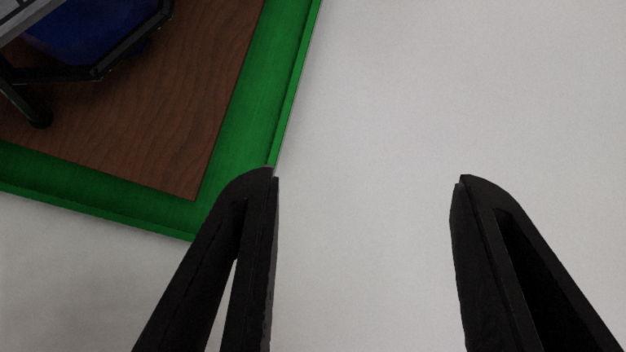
| distance from the tripod at (19, 95) to the spot at (43, 149) | 4.2 cm |
| Distance (the spot at (624, 250), the spot at (124, 238)) | 22.2 cm |
| d(the spot at (179, 110), the spot at (619, 104)) | 19.9 cm |
| distance the spot at (169, 285) to the spot at (8, 307) | 24.9 cm |
| the spot at (169, 285) camera depth | 9.4 cm |
